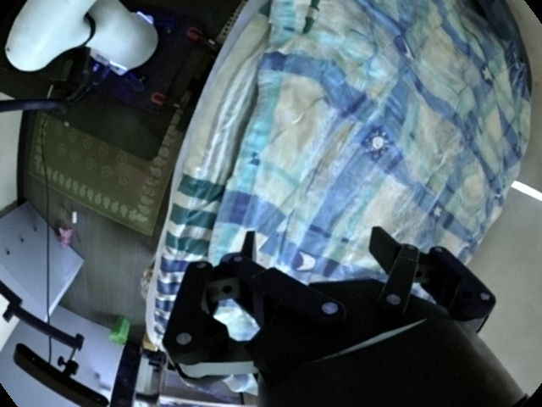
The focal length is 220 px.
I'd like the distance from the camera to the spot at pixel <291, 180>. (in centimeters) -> 45.6
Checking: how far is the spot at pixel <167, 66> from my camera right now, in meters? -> 0.506
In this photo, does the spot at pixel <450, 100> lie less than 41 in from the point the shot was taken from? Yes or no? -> yes
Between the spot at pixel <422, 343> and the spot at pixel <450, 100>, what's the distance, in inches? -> 28.5
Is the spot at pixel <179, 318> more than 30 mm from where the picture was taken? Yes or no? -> yes
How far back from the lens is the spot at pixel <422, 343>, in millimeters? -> 31
